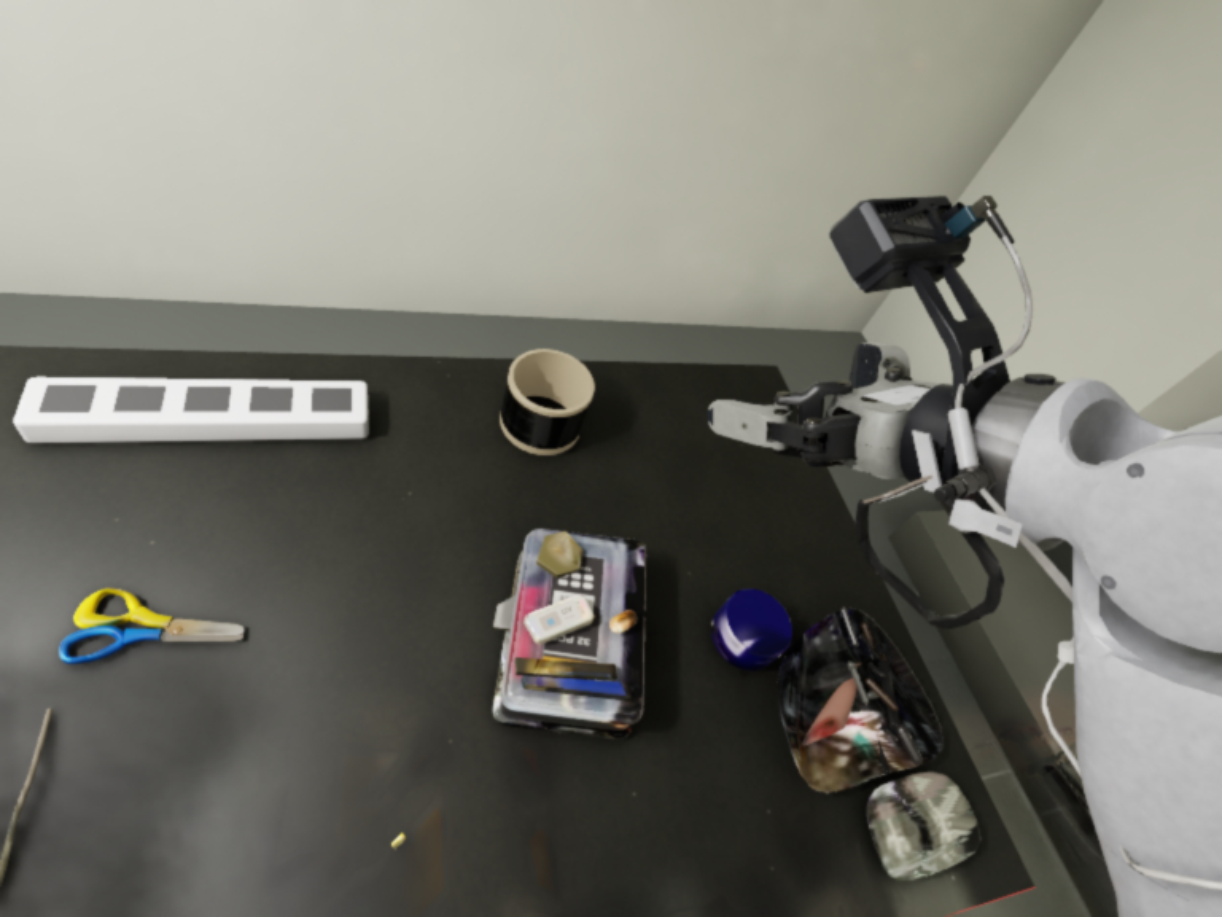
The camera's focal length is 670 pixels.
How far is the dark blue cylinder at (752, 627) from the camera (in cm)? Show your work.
Actual size ≈ 7.5 cm
Opposite edges: (723, 657), (779, 602)
Size in pixels = √((779 − 723)² + (657 − 602)²) = 78 px
Depth = focal length × actual size ÷ size in pixels = 670 × 7.5 ÷ 78 = 64.4 cm
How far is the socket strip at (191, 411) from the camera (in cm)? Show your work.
Actual size ≈ 5.9 cm
Opposite edges: (191, 378), (191, 440)
Size in pixels = 440 − 378 = 62 px
Depth = focal length × actual size ÷ size in pixels = 670 × 5.9 ÷ 62 = 63.8 cm
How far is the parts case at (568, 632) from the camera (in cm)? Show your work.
Actual size ≈ 11.6 cm
Opposite edges: (506, 632), (644, 634)
Size in pixels = √((644 − 506)² + (634 − 632)²) = 138 px
Depth = focal length × actual size ÷ size in pixels = 670 × 11.6 ÷ 138 = 56.3 cm
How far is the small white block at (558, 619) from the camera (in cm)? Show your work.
Actual size ≈ 5.5 cm
Opposite edges: (528, 631), (589, 607)
Size in pixels = √((589 − 528)² + (631 − 607)²) = 66 px
Depth = focal length × actual size ÷ size in pixels = 670 × 5.5 ÷ 66 = 55.8 cm
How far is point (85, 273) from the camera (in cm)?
161.9
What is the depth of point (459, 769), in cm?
51.3
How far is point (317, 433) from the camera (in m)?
0.647
